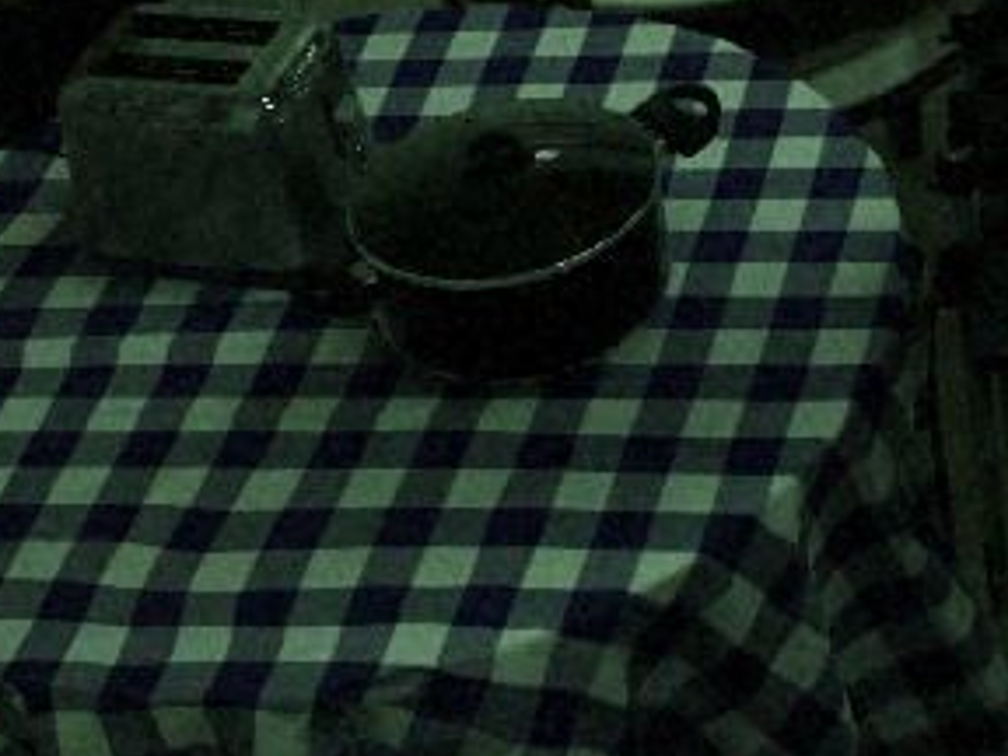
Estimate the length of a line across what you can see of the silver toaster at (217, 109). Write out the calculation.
Actual size ≈ 22.5 cm
Edges: (207, 283), (223, 7)
Size in the image = √((223 − 207)² + (283 − 7)²) = 276 px
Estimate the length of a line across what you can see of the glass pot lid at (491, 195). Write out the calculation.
Actual size ≈ 24.8 cm
Edges: (347, 224), (661, 162)
Size in the image = √((661 − 347)² + (224 − 162)²) = 320 px
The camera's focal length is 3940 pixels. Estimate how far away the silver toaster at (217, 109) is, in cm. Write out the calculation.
Distance from the camera = focal length × actual size ÷ size in the image = 3940 × 22.5 ÷ 276 = 321.2 cm
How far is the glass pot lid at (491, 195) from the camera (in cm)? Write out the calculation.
Distance from the camera = focal length × actual size ÷ size in the image = 3940 × 24.8 ÷ 320 = 305.4 cm
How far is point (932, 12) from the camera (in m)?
3.98
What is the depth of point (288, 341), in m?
3.14
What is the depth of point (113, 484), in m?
3.02
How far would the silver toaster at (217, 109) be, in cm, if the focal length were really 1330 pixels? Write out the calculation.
Distance from the camera = focal length × actual size ÷ size in the image = 1330 × 22.5 ÷ 276 = 108.4 cm
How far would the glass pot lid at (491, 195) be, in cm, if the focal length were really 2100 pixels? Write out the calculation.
Distance from the camera = focal length × actual size ÷ size in the image = 2100 × 24.8 ÷ 320 = 162.8 cm
